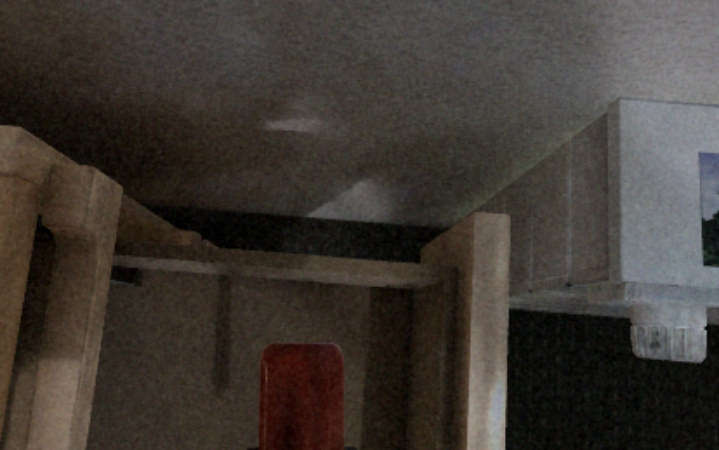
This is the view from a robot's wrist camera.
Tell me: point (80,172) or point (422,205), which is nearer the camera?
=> point (80,172)
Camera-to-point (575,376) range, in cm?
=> 92.4
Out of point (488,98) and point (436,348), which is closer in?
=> point (436,348)
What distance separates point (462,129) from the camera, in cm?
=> 42.7
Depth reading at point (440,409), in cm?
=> 27.0
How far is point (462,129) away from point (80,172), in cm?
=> 29.9
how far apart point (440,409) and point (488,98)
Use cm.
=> 21.5
